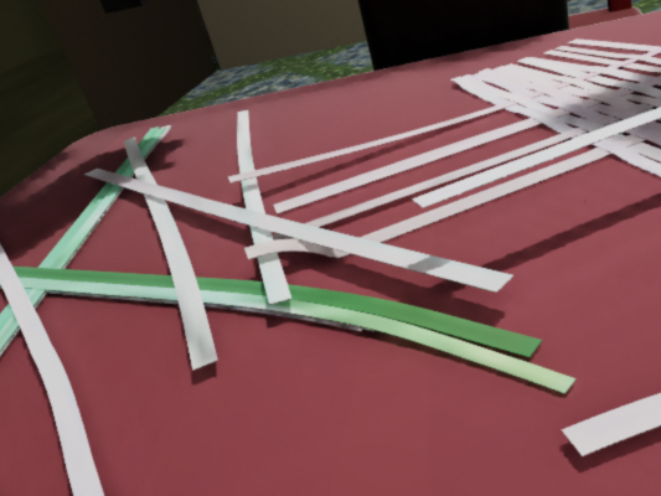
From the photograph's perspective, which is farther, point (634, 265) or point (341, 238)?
point (341, 238)

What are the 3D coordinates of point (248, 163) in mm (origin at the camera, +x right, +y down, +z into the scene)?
(-48, -50, 380)

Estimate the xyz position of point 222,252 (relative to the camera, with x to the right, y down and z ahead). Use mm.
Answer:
(-50, 2, 299)

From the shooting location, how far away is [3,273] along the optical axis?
33.0 centimetres

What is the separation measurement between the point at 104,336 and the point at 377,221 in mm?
124

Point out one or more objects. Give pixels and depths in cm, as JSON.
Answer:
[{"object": "straight white strip", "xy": [634, 120], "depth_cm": 22.5}, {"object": "long white strip", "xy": [83, 459], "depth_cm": 19.1}]

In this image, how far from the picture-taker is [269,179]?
14.34 inches

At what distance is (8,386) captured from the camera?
24.7cm

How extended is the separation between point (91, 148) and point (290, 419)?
0.405 metres

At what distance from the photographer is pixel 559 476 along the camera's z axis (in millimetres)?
149

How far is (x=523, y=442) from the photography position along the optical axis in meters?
0.160

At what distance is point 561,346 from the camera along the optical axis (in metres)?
0.186

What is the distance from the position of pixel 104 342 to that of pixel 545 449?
0.174 meters

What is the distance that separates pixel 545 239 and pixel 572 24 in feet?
3.088

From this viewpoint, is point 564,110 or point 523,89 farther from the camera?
point 523,89

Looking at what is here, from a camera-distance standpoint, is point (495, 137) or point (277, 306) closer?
point (277, 306)

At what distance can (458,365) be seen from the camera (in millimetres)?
191

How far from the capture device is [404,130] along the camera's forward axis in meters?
0.376
